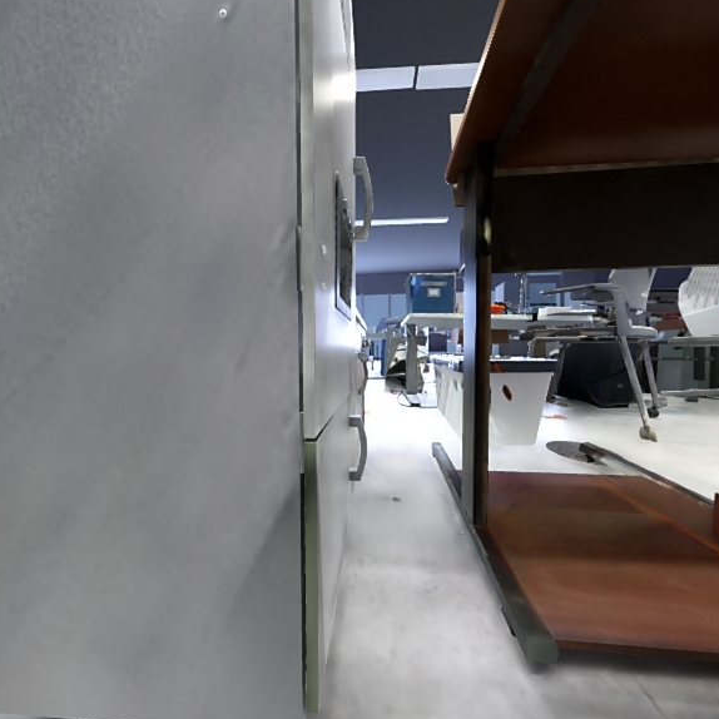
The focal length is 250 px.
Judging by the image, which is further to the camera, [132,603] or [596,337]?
[596,337]

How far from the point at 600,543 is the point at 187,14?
0.782 meters

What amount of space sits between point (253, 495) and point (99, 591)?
0.147m

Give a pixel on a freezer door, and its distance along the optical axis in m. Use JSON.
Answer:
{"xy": [326, 569], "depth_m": 0.220}

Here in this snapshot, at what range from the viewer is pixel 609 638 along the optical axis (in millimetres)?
264

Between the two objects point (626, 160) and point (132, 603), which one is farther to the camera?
point (626, 160)

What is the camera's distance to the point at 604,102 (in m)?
0.348

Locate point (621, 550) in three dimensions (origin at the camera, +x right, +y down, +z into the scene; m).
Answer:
(0.425, 0.307, 0.381)

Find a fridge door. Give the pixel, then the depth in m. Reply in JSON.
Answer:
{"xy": [321, 72], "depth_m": 0.193}

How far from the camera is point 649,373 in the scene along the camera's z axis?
1267 millimetres

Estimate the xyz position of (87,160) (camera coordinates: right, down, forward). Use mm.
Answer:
(-192, -141, 189)

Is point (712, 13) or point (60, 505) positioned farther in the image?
point (712, 13)

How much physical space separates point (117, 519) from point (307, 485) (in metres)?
0.149

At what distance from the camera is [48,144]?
19.1cm

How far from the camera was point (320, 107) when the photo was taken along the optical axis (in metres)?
0.190

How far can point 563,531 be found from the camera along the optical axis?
425 millimetres

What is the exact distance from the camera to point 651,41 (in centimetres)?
27.9

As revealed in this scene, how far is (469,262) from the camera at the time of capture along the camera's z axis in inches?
18.45

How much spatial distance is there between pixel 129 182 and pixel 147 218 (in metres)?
0.028
